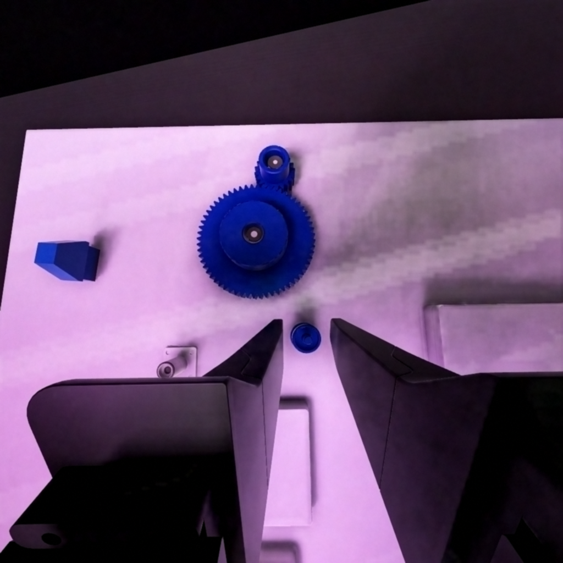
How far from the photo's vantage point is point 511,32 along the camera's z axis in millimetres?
160

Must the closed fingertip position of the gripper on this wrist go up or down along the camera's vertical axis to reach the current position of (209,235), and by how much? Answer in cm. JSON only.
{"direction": "up", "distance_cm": 4.6}

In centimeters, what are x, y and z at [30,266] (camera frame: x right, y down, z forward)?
(-14.2, -0.9, 13.4)

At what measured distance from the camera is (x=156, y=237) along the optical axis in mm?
136

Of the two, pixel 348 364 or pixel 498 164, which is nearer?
pixel 348 364

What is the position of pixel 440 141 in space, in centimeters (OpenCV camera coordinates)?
(9.5, -8.4, 14.2)

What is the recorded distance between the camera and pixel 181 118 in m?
0.153

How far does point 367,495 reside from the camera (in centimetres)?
11.7

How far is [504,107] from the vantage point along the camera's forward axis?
0.499 feet

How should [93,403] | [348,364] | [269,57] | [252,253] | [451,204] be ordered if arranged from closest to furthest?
[93,403], [348,364], [252,253], [451,204], [269,57]

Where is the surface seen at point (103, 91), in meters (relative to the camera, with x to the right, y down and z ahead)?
(-0.118, -0.125, 0.156)

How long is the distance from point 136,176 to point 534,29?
0.917ft

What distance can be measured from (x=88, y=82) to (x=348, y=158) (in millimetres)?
179

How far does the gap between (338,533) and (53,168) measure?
25.2 centimetres

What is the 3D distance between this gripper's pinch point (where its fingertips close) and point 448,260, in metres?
0.092

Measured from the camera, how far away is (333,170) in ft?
0.461

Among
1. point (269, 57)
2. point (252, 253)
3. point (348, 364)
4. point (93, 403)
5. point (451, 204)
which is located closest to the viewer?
point (93, 403)

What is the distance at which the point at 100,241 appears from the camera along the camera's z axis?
0.445ft

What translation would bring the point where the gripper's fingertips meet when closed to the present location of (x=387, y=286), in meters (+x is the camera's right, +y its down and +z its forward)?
(0.047, -0.019, 0.024)

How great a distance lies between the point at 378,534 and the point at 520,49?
302mm

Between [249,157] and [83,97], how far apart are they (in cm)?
12.2

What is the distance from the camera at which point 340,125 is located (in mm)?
144

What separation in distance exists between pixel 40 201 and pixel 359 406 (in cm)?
19.8

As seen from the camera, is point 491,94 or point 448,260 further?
point 491,94

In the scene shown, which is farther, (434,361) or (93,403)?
(434,361)

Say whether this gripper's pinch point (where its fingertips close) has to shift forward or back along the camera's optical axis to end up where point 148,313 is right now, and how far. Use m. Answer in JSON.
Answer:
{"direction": "forward", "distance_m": 0.023}

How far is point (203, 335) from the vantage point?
12.8 cm
